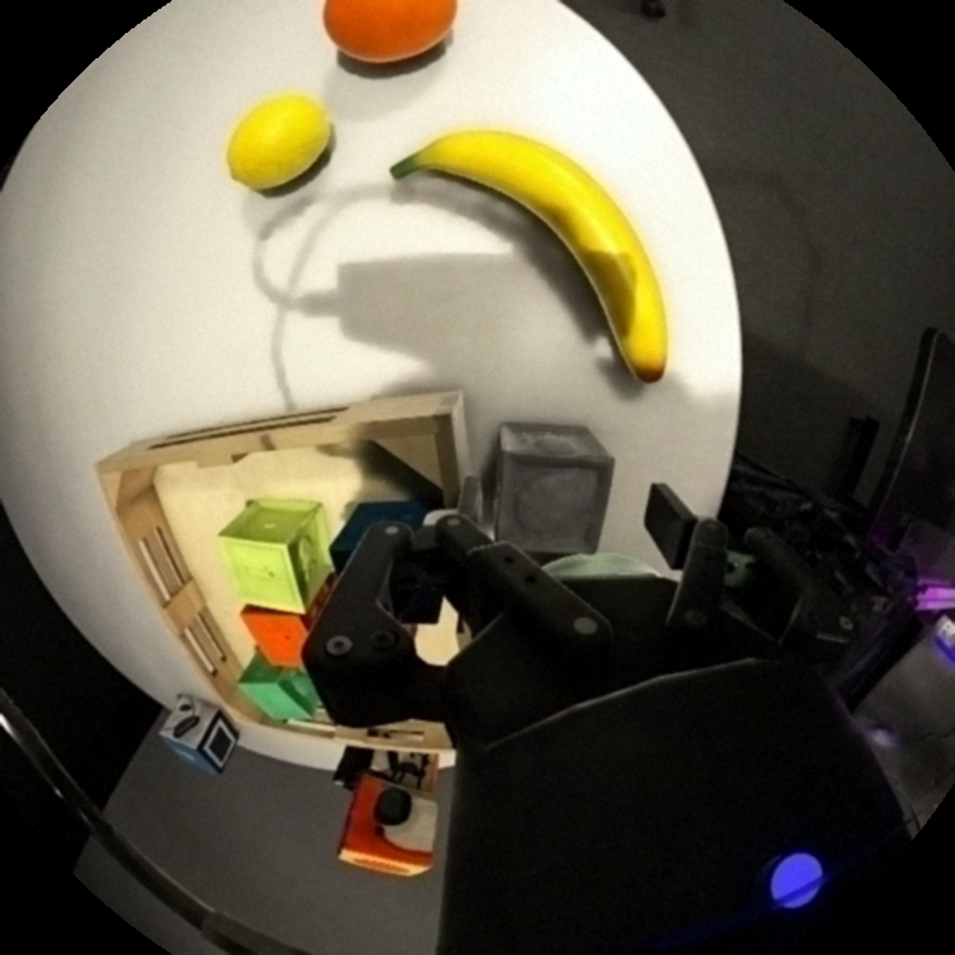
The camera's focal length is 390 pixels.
How far left/right, up/down and in/out from the fingertips is the spot at x=660, y=339?
A) 0.052 m right, 0.068 m down and 0.036 m forward
B) 0.052 m left, 0.068 m up and 0.036 m forward
C) 0.052 m left, 0.068 m down and 0.036 m forward
D) 0.052 m right, 0.068 m up and 0.036 m forward
D) 0.052 m right, 0.068 m up and 0.036 m forward

How far left/right, up/down and in/out from the fingertips is the yellow banana at x=615, y=249?
A) 0.024 m left, 0.110 m down and 0.030 m forward
B) 0.024 m right, 0.110 m down and 0.030 m forward
C) 0.024 m right, 0.110 m up and 0.030 m forward
D) 0.024 m left, 0.110 m up and 0.030 m forward
C) 0.024 m right, 0.110 m up and 0.030 m forward

How far left/right, up/down and in/out from the fingertips is the yellow lemon at x=299, y=123?
A) 0.129 m right, 0.186 m up and 0.021 m forward
B) 0.129 m left, 0.186 m up and 0.021 m forward
C) 0.129 m right, 0.186 m down and 0.021 m forward
D) 0.129 m left, 0.186 m down and 0.021 m forward
B) 0.129 m left, 0.186 m up and 0.021 m forward

How far left/right, up/down and in/out from the fingertips is the light green cube at x=282, y=539?
A) 0.156 m right, 0.044 m down and 0.016 m forward
B) 0.156 m left, 0.044 m up and 0.016 m forward
C) 0.156 m left, 0.044 m down and 0.016 m forward
D) 0.156 m right, 0.044 m up and 0.016 m forward
C) 0.156 m left, 0.044 m down and 0.016 m forward

How far left/right, up/down and in/out from the fingertips is the spot at x=431, y=73?
A) 0.069 m right, 0.236 m down and 0.067 m forward
B) 0.069 m right, 0.236 m up and 0.067 m forward
C) 0.069 m left, 0.236 m up and 0.067 m forward
D) 0.069 m left, 0.236 m down and 0.067 m forward
C) 0.069 m left, 0.236 m up and 0.067 m forward

